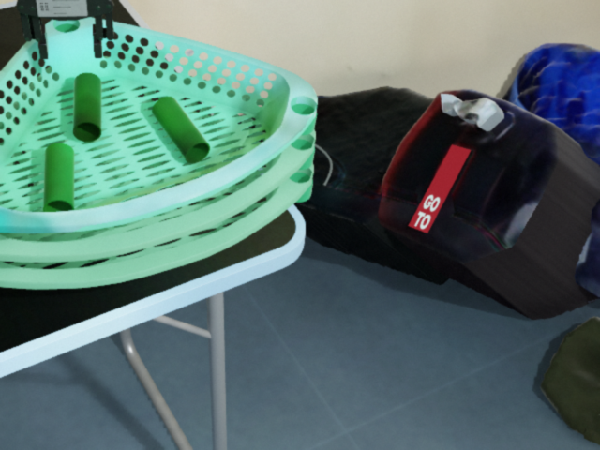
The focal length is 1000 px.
Measured from the camera, the short green tube at column 167, row 105 is 1.09 metres away.
The range from the camera to the spot at pixel column 597, row 433 is 1.88 metres.
Comparing how far the spot at pixel column 143, row 202 and the crumpled white wrapper at column 489, row 112 are from the camera, the farther is the crumpled white wrapper at column 489, row 112.
Checking the short green rod at column 86, row 116 against the spot at pixel column 592, row 217, the farther from the camera turns out to be the spot at pixel column 592, row 217.
